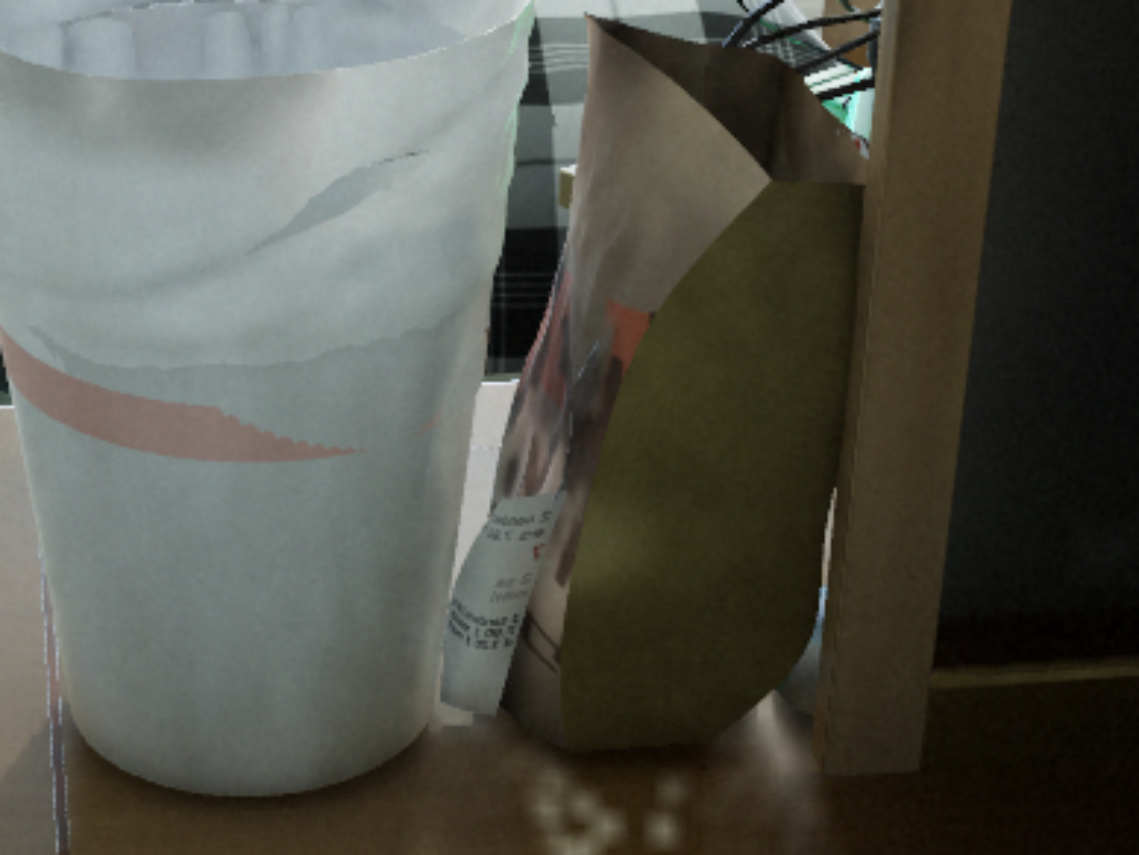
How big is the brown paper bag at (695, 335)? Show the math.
Physical size ≈ 30.0 cm
Opposite edges: (601, 748), (761, 53)
Size in pixels = √((761 - 601)² + (748 - 53)²) = 713 px
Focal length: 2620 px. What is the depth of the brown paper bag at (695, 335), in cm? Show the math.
Depth = focal length × physical size / size in pixels = 2620 × 30.0 / 713 = 110.2 cm
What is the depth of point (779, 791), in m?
1.082
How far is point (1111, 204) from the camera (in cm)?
99.1
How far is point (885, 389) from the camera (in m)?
1.008
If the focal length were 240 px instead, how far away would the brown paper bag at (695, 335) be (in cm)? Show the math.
Depth = focal length × physical size / size in pixels = 240 × 30.0 / 713 = 10.1 cm
